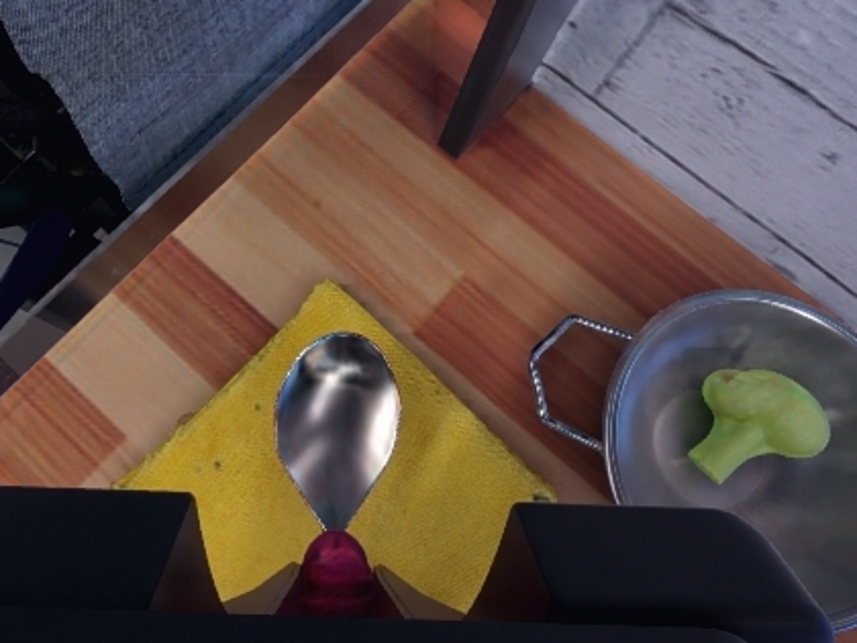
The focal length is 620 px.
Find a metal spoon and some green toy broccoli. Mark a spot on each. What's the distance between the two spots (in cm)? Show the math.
Metal spoon: pixel (319, 390), depth ≈ 16.1 cm
Green toy broccoli: pixel (739, 431), depth ≈ 19.3 cm
Difference across the image ≈ 13.1 cm
Depth difference = 19.3 - 16.1 = 3.2 cm
Straight-line distance = sqrt(difference across the image^2 + depth difference^2) = sqrt(13.1^2 + 3.2^2) = 13.5 cm
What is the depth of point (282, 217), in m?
0.224
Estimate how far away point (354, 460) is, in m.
0.160
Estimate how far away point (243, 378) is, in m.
0.200
